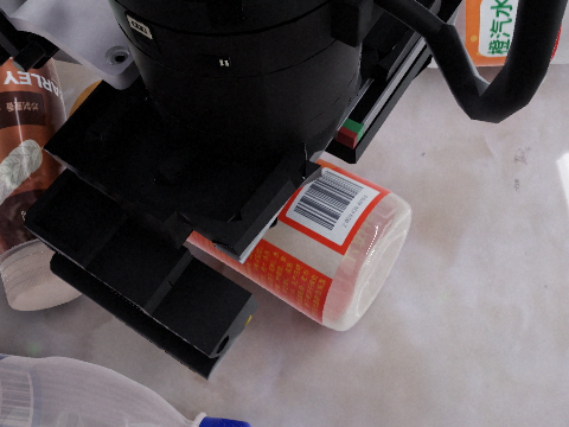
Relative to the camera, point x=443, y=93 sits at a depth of 12.0 inches.
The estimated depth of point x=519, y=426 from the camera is 9.2 inches.
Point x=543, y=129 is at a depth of 11.4 inches.
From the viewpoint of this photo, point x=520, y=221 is 10.6 inches away.
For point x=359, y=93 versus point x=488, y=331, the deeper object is point x=488, y=331.
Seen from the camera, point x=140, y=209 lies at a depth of 5.6 inches.
